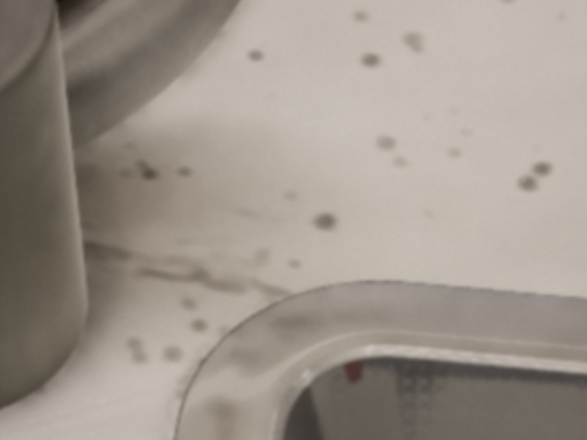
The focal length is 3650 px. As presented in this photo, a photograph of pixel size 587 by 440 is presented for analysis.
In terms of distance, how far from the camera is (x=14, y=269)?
496 mm

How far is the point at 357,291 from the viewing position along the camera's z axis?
52.5cm

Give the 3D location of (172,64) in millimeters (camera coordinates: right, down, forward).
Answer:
(-18, -23, 552)

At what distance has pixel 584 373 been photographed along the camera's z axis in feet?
1.686

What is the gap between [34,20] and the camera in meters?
0.478

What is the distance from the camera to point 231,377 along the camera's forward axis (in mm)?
514

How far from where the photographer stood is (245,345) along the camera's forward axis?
0.519 metres

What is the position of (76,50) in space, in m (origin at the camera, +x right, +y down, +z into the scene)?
(-0.032, -0.025, 0.542)

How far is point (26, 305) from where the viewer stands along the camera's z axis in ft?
1.649

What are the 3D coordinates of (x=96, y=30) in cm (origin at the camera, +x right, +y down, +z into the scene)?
(-2.9, -2.8, 54.5)

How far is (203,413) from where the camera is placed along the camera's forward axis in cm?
51.1

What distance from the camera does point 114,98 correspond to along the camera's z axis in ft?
1.788
